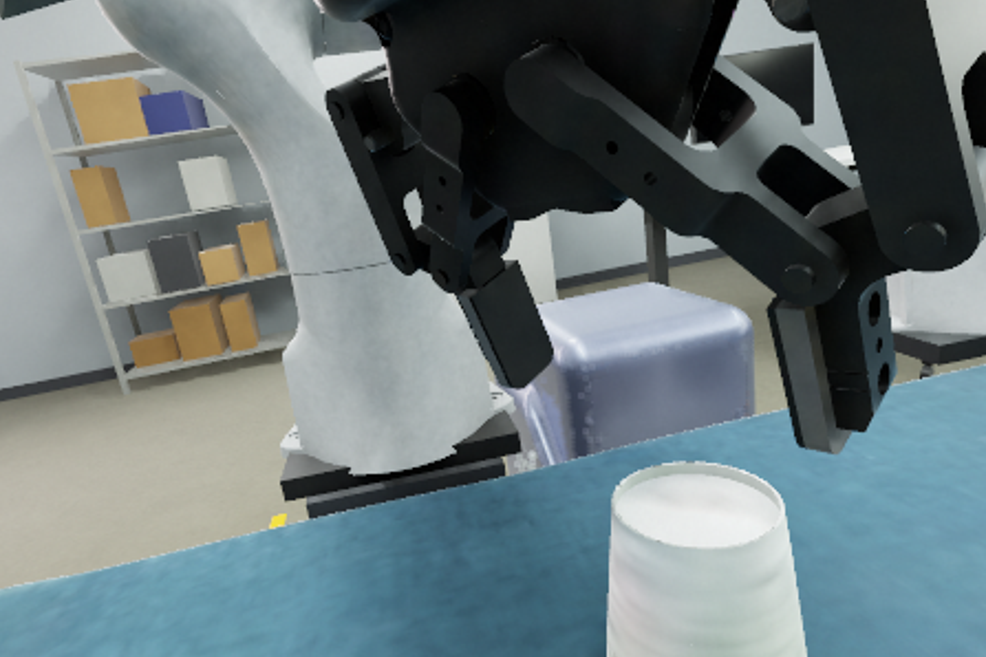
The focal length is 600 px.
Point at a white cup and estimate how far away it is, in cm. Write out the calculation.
Pixel: (720, 572)
Edges: (606, 645), (800, 610)
Apparent span = √((800 − 606)² + (645 − 610)²) = 197 px
Actual span ≈ 6.4 cm
Depth = focal length × actual span ÷ apparent span = 600 × 6.4 ÷ 197 = 19.5 cm
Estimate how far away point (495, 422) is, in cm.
45.5
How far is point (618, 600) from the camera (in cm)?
20.5
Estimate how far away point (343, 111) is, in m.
0.167
